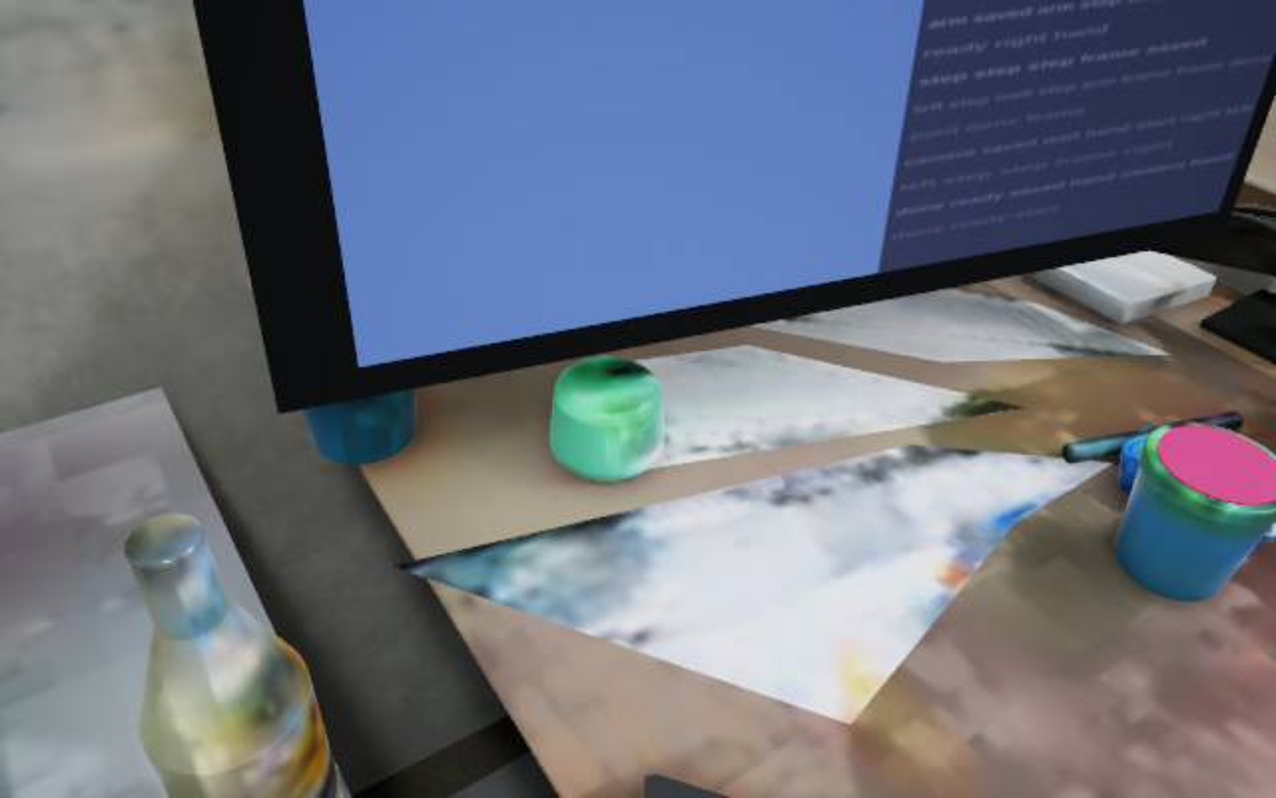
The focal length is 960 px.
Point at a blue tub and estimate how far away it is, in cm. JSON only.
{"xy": [1199, 527], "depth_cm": 49.3}
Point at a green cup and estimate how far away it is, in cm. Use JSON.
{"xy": [613, 396], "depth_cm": 57.8}
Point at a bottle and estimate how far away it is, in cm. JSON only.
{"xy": [244, 687], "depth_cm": 36.3}
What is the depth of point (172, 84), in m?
0.694
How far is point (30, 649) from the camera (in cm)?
59.8
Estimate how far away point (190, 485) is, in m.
0.719
